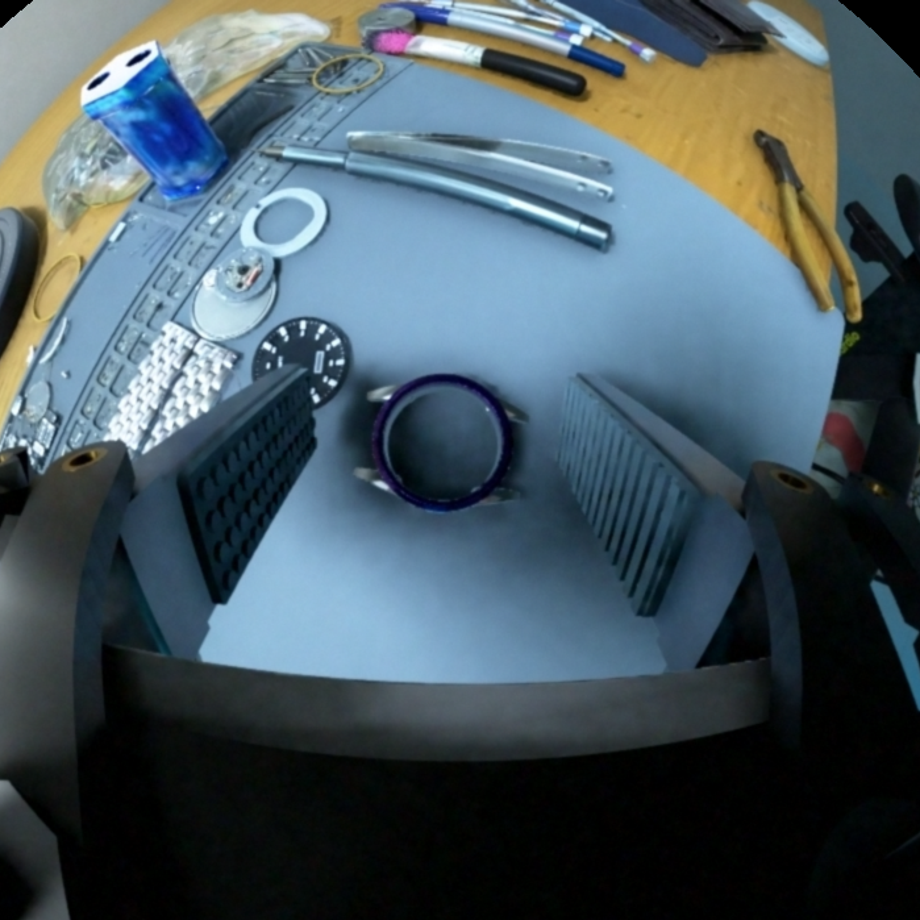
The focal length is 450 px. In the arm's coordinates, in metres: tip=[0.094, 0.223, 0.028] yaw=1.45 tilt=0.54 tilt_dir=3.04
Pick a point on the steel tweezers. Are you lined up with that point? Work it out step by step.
Steel tweezers: pixel (462, 153)
Where the gripper would land: (438, 423)
Offset right in the image ~ 0.006 m
Offset up in the image ~ 0.102 m
Image right, in the arm's axes = (cos(yaw), sin(yaw)) = (cos(1.45), sin(1.45)) = (0.121, 0.993)
Image up, in the arm's axes = (-sin(yaw), cos(yaw)) = (-0.993, 0.121)
Move = offset right * image right + offset up * image up = 0.006 * (0.121, 0.993) + 0.102 * (-0.993, 0.121) = (-0.101, 0.018) m
New position = tip + move = (0.094, 0.223) + (-0.101, 0.018) = (-0.007, 0.241) m
Distance to move = sqrt((-0.101)**2 + 0.018**2) = 0.103 m
Lined up (within 0.02 m)? 0.103 >= 0.02, so no
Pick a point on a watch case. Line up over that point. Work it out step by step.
Watch case: pixel (503, 412)
Where the gripper would land: (438, 423)
Offset right in the image ~ 0.018 m
Offset up in the image ~ 0.001 m
Image right, in the arm's axes = (cos(yaw), sin(yaw)) = (cos(1.45), sin(1.45)) = (0.121, 0.993)
Image up, in the arm's axes = (-sin(yaw), cos(yaw)) = (-0.993, 0.121)
Move = offset right * image right + offset up * image up = 0.018 * (0.121, 0.993) + 0.001 * (-0.993, 0.121) = (0.001, 0.018) m
New position = tip + move = (0.094, 0.223) + (0.001, 0.018) = (0.095, 0.241) m
Distance to move = sqrt(0.001**2 + 0.018**2) = 0.018 m
Lined up already (within 0.02 m)? 0.018 < 0.02, so yes
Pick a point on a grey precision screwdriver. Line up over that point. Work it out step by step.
Grey precision screwdriver: pixel (513, 207)
Where the gripper would land: (438, 423)
Offset right in the image ~ 0.023 m
Offset up in the image ~ 0.074 m
Image right, in the arm's axes = (cos(yaw), sin(yaw)) = (cos(1.45), sin(1.45)) = (0.121, 0.993)
Image up, in the arm's axes = (-sin(yaw), cos(yaw)) = (-0.993, 0.121)
Move = offset right * image right + offset up * image up = 0.023 * (0.121, 0.993) + 0.074 * (-0.993, 0.121) = (-0.071, 0.032) m
New position = tip + move = (0.094, 0.223) + (-0.071, 0.032) = (0.023, 0.255) m
Distance to move = sqrt((-0.071)**2 + 0.032**2) = 0.078 m
Lined up already (within 0.02 m)? 0.078 >= 0.02, so no
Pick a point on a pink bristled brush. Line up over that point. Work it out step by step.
Pink bristled brush: pixel (542, 76)
Where the gripper would land: (438, 423)
Offset right in the image ~ 0.041 m
Offset up in the image ~ 0.162 m
Image right, in the arm's axes = (cos(yaw), sin(yaw)) = (cos(1.45), sin(1.45)) = (0.121, 0.993)
Image up, in the arm's axes = (-sin(yaw), cos(yaw)) = (-0.993, 0.121)
Move = offset right * image right + offset up * image up = 0.041 * (0.121, 0.993) + 0.162 * (-0.993, 0.121) = (-0.156, 0.060) m
New position = tip + move = (0.094, 0.223) + (-0.156, 0.060) = (-0.062, 0.283) m
Distance to move = sqrt((-0.156)**2 + 0.060**2) = 0.167 m
Lined up already (within 0.02 m)? 0.167 >= 0.02, so no
